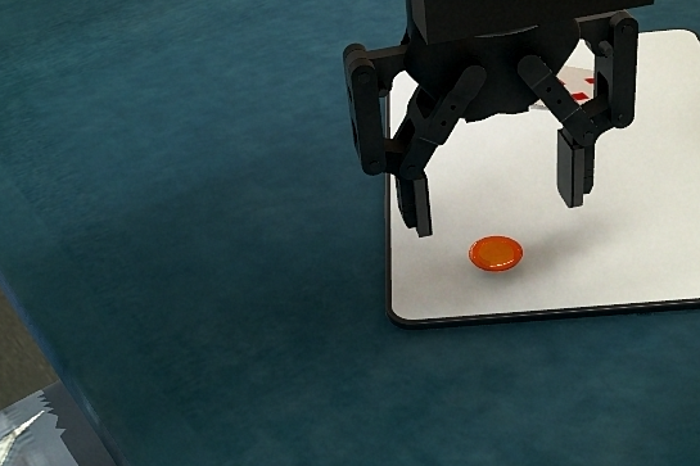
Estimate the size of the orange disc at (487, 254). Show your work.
Actual span ≈ 2.8 cm
Opposite edges: (469, 254), (522, 254)
Span in the image = 522 - 469 = 53 px
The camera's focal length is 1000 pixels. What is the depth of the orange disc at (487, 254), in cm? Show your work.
Depth = focal length × actual span / span in the image = 1000 × 2.8 / 53 = 52.8 cm
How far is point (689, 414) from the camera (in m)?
0.446
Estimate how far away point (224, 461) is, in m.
0.454
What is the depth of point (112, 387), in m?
0.502
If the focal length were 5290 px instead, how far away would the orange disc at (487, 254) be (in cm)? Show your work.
Depth = focal length × actual span / span in the image = 5290 × 2.8 / 53 = 279.5 cm
